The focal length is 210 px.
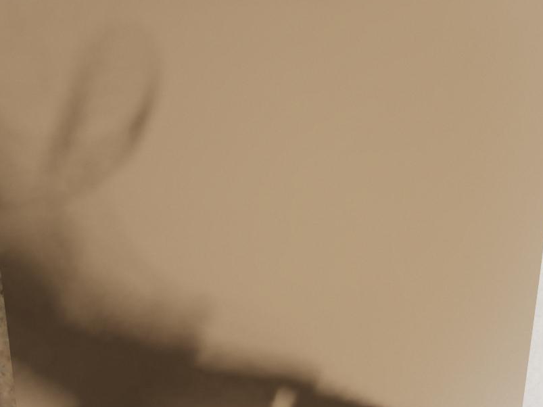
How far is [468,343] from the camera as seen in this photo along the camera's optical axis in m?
0.07

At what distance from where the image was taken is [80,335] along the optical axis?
72 millimetres

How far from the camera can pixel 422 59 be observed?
74 mm

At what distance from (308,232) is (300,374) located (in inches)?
2.10

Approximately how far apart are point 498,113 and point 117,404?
0.556 ft

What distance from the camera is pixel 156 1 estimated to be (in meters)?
0.07

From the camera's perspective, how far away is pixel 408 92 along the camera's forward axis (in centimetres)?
7.4

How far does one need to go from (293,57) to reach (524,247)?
0.339 feet

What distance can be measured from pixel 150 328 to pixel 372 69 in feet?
0.38

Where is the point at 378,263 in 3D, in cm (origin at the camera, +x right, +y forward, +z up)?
(3.7, 7.4, -2.2)

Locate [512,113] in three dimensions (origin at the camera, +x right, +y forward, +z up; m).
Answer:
(0.080, 0.075, 0.029)

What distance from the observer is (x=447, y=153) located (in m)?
0.07

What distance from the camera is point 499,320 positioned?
0.07 meters

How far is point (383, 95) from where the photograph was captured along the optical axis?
0.07 meters

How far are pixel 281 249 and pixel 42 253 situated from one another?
83 millimetres

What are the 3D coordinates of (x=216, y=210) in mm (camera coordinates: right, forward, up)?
(-19, 73, -4)

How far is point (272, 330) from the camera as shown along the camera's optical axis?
0.07 m

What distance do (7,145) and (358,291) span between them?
129 mm
